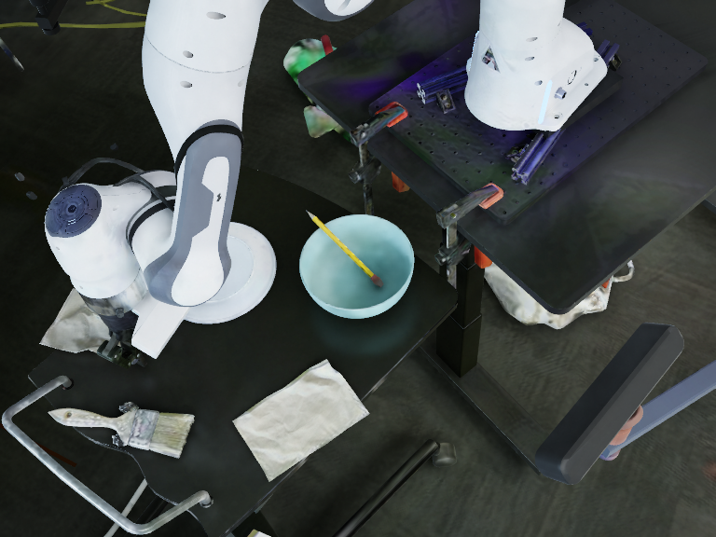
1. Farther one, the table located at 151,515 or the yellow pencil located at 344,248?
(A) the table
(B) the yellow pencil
A
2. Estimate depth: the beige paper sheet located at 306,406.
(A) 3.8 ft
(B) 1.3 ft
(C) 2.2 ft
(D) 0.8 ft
A
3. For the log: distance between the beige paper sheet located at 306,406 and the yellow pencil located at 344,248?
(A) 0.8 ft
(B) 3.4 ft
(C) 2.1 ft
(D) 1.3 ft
A
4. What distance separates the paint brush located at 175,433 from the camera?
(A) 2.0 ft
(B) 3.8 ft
B
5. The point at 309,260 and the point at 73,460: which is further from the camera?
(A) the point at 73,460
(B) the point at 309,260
A
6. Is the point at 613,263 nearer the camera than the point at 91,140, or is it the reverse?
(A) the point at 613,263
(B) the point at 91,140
A
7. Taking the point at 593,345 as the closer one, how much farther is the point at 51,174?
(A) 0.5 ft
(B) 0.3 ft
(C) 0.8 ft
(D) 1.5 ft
D
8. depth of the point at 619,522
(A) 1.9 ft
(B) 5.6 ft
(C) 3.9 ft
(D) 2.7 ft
B
